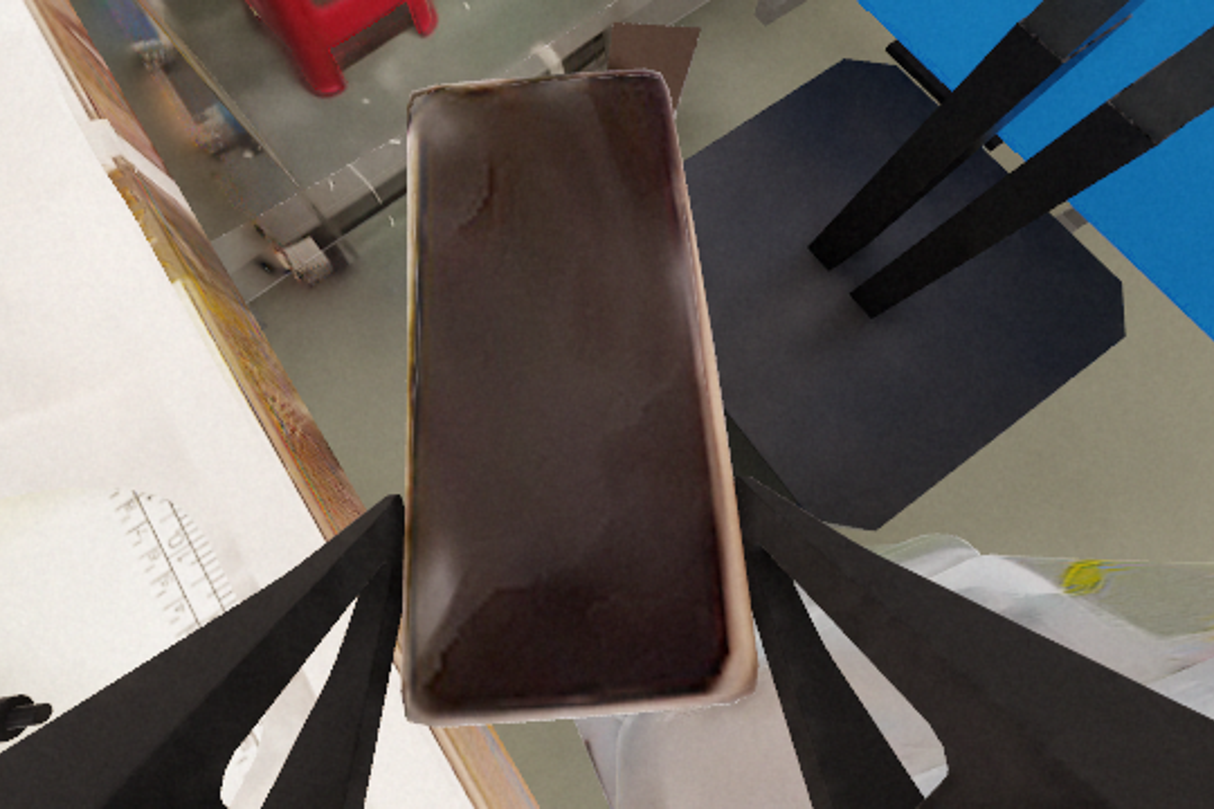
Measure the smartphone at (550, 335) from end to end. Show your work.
True size: about 15.2 cm
Opposite edges: (529, 76), (583, 716)
Apparent size = sqrt((583 - 529)^2 + (716 - 76)^2) = 642 px
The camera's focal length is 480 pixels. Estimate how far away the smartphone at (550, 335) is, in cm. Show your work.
Distance from the camera = focal length * true size / apparent size = 480 * 15.2 / 642 = 11.4 cm
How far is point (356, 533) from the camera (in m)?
0.089
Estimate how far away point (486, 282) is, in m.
0.115
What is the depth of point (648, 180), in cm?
11.9
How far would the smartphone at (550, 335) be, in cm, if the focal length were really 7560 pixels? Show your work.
Distance from the camera = focal length * true size / apparent size = 7560 * 15.2 / 642 = 179.0 cm
